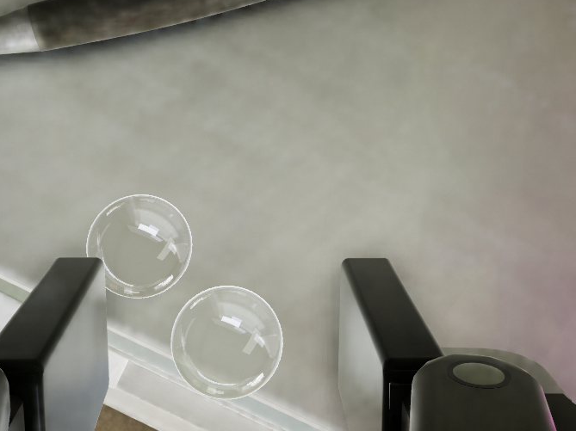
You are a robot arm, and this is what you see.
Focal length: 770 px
(1) Aligning with point 235,47. Lateral correction? Vertical correction (mm)?
Solution: 1 to the right, then 40 up
(2) How far should the hand move laterally to line up with the clear sphere located at 232,320 (mm)?
Solution: 1 to the right
(3) Distance and direction, both horizontal and vertical, from the gripper's aim to point 109,18 (mm)?
Solution: 23 to the left, then 46 up
(4) How much does the wrist need to advance for the fingertips to be even with the clear sphere located at 232,320 (mm)?
Solution: 12
(5) Along the approach axis only, how far from the fingertips to point 235,47 (mm)?
Solution: 47
